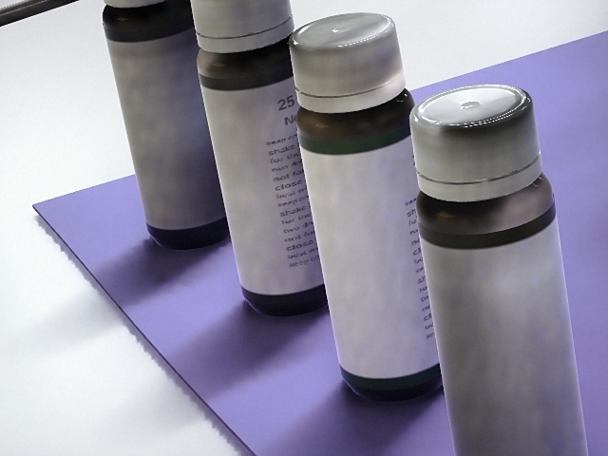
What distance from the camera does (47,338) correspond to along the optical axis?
1.598 feet

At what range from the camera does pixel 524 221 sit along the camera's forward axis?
1.142 ft

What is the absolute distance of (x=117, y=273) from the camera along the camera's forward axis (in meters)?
0.508

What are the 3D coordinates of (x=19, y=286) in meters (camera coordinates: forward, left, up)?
(0.519, 0.072, -0.015)

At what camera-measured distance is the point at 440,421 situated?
41.2cm

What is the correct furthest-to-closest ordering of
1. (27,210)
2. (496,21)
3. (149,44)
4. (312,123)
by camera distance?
(496,21) > (27,210) > (149,44) > (312,123)

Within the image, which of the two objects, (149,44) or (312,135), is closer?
(312,135)

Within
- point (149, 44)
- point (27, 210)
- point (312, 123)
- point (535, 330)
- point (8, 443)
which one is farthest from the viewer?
point (27, 210)

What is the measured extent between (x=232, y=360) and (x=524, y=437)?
0.106m

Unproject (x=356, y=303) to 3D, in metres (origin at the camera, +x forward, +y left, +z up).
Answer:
(0.414, -0.011, -0.015)

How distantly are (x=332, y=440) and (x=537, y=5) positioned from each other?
0.916ft

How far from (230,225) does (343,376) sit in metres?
0.056

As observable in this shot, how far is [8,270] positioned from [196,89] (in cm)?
7.3

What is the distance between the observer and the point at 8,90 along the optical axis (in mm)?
669

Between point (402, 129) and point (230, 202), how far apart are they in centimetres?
7.1

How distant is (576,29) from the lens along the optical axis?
24.75 inches

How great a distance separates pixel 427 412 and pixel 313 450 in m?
0.025

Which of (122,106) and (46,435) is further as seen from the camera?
(122,106)

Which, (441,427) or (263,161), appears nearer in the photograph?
(441,427)

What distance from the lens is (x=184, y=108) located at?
0.499 metres

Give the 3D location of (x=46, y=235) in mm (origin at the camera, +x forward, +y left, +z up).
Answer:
(548, 69, -2)

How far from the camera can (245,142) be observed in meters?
0.451

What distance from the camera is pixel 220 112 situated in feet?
1.480
